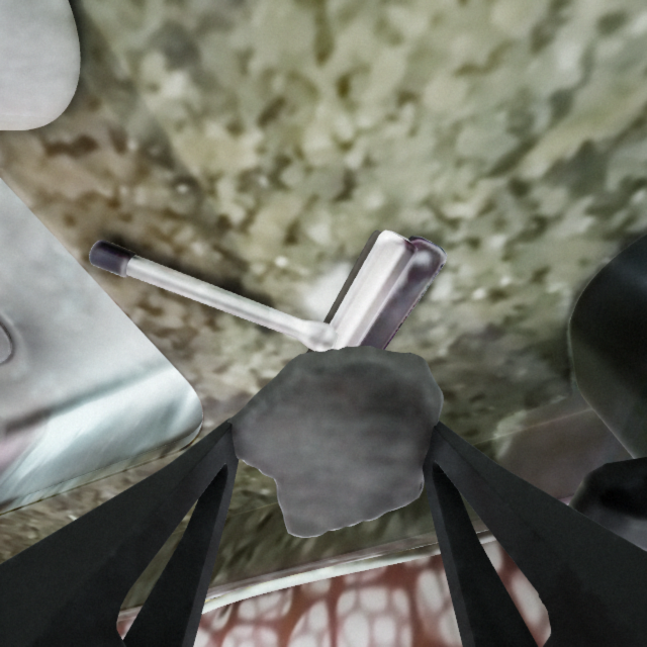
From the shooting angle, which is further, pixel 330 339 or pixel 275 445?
pixel 330 339

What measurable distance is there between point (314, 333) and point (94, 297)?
0.261 metres

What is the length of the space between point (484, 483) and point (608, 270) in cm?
17.0

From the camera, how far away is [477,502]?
2.74 inches

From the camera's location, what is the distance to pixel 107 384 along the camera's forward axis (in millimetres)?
361

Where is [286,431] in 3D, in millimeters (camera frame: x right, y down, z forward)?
(-12, 34, 100)

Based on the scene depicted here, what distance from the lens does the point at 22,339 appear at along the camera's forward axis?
0.337 metres

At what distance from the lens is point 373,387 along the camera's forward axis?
0.291 feet

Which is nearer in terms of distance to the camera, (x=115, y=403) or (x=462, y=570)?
(x=462, y=570)

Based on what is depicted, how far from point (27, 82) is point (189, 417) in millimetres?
241

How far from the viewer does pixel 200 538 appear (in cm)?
8.7

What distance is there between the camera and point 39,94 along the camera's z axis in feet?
0.371

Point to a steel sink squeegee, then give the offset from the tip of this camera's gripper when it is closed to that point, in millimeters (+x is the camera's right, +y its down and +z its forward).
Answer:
(404, 276), offset (41, -62, 55)

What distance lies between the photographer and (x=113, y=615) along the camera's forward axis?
0.050 meters

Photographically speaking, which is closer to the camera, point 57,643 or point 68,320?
point 57,643

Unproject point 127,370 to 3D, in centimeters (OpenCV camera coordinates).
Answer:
(-22.1, 5.3, 35.4)

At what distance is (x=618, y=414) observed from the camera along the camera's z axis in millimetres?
172
